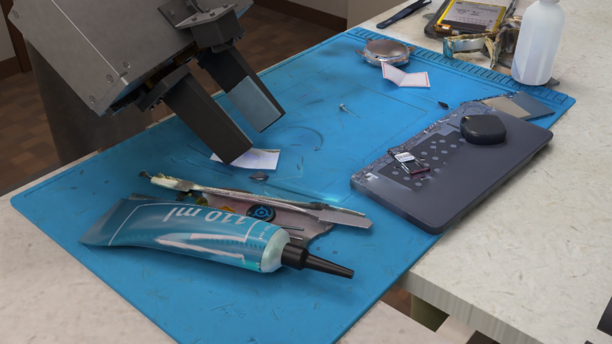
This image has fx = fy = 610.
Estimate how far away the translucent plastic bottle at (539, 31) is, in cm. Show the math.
Real span ≈ 7.2 cm
Edge pixels: (527, 84), (547, 3)
Apparent span = √((547 - 527)² + (84 - 3)²) = 83 px
Depth = focal length · real span / apparent span = 610 · 7.2 / 83 = 52.9 cm
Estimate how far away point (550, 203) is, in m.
0.42
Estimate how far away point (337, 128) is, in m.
0.49
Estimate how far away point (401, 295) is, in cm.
154.8
